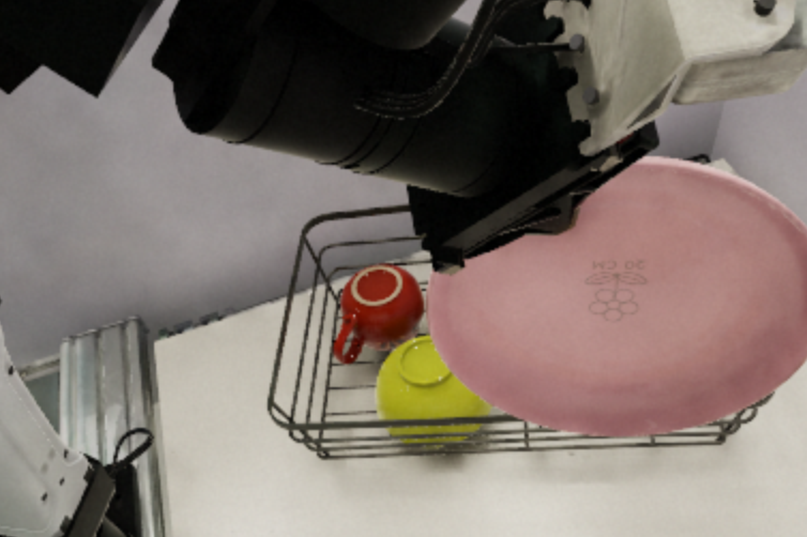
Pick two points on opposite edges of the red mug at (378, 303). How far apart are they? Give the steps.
Physical size: about 8.4 cm
Endpoints: (378, 265), (378, 350)
Apparent size = 350 - 265 = 85 px
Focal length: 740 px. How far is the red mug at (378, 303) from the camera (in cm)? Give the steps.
Depth = focal length * physical size / apparent size = 740 * 8.4 / 85 = 73.1 cm
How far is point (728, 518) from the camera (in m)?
0.622
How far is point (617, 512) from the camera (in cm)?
63.8
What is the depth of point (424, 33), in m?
0.190
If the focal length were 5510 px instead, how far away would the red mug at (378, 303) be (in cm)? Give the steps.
Depth = focal length * physical size / apparent size = 5510 * 8.4 / 85 = 544.5 cm
